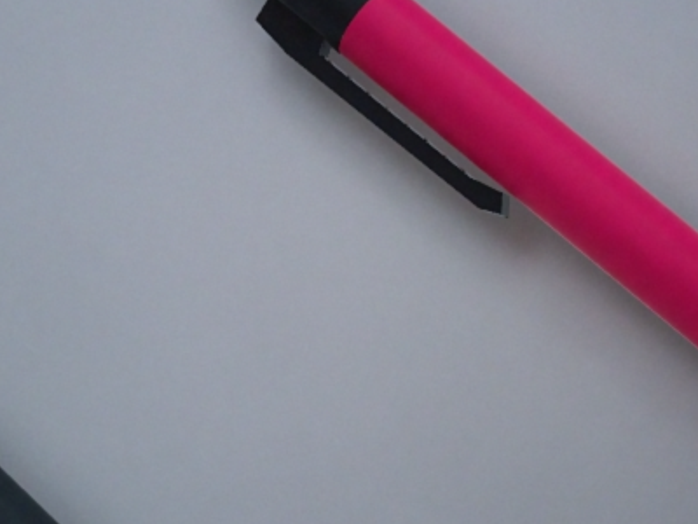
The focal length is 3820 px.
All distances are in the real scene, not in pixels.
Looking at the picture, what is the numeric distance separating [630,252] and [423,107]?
1.16 inches

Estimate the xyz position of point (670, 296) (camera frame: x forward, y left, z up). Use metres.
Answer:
(0.422, -0.036, -0.004)

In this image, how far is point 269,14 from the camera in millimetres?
439

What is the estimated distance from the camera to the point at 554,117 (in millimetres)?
430

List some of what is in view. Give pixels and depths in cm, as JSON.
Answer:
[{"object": "pink pen", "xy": [470, 114], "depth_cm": 42.9}]

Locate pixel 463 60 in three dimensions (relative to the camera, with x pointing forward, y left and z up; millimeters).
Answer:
(431, -13, 23)

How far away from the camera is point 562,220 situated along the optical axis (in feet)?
1.399

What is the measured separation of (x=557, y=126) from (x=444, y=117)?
0.042 feet

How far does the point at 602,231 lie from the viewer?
0.424 m

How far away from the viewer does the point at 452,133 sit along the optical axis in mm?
431

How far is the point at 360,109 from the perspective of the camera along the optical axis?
43.5 centimetres

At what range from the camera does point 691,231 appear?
1.393 ft

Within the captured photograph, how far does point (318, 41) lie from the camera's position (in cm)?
43.7
